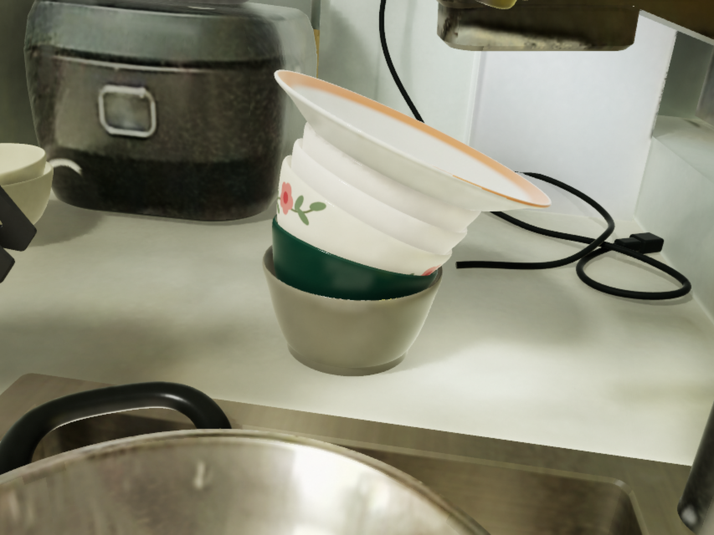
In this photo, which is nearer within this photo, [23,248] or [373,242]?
[23,248]

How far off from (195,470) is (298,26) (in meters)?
0.555

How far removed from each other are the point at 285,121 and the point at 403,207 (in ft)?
1.129

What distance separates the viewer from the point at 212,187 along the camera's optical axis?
663 millimetres

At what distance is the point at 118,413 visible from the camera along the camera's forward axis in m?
0.404

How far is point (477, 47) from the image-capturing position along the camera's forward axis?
0.213m

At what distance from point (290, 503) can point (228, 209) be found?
0.386 metres

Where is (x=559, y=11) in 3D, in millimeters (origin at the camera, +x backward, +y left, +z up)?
(-209, -65, 82)

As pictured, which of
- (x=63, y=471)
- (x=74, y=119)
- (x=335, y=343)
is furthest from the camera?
(x=74, y=119)

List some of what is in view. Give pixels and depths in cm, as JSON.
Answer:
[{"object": "white bowl", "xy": [392, 224], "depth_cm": 39.3}, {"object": "deep plate", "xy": [413, 150], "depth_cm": 50.7}, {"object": "flowered bowl", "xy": [369, 242], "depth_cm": 39.6}, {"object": "black power cord", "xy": [651, 296], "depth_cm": 58.0}]

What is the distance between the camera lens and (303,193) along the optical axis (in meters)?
0.404

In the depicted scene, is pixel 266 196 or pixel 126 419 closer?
pixel 126 419

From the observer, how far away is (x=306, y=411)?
0.411 m

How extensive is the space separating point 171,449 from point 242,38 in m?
0.411

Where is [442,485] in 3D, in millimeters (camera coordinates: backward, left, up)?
(-389, -51, -129)

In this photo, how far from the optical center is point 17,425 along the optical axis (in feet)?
1.139

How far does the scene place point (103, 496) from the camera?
0.341 metres

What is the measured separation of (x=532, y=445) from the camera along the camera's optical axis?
1.290 feet
